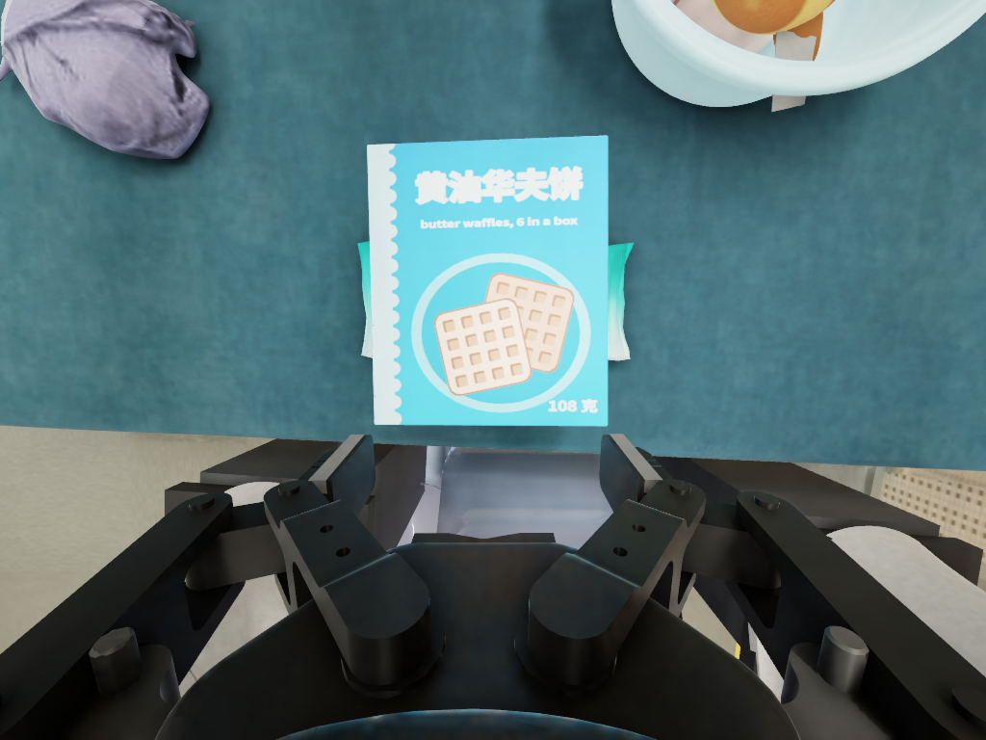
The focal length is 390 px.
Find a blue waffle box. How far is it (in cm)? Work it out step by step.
Location: (531, 216)
Opposite edges: (487, 139), (487, 425)
Size in the image = 425 - 139 = 286 px
Actual size: about 16.2 cm
Depth = focal length * actual size / size in the image = 390 * 16.2 / 286 = 22.1 cm
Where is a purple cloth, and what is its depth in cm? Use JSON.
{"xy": [127, 59], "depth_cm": 27.4}
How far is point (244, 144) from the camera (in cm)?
31.6
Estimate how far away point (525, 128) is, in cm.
31.1
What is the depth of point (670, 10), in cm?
21.2
